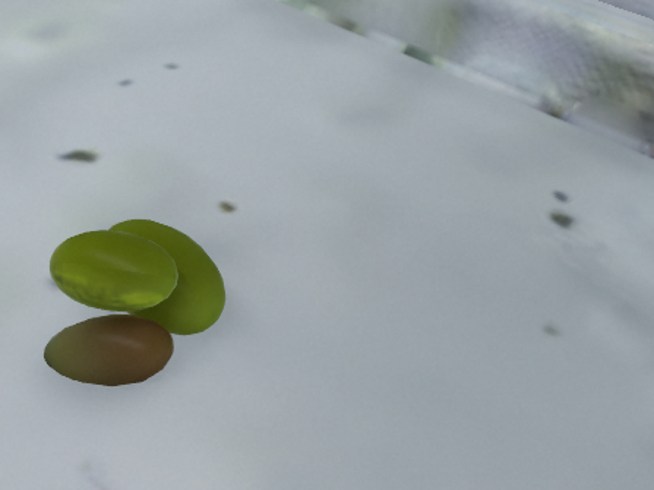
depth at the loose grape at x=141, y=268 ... 16.4 cm.
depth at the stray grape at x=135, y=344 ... 17.1 cm.
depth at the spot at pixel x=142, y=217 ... 21.5 cm.
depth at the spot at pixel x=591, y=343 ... 19.3 cm.
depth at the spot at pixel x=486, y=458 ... 16.7 cm.
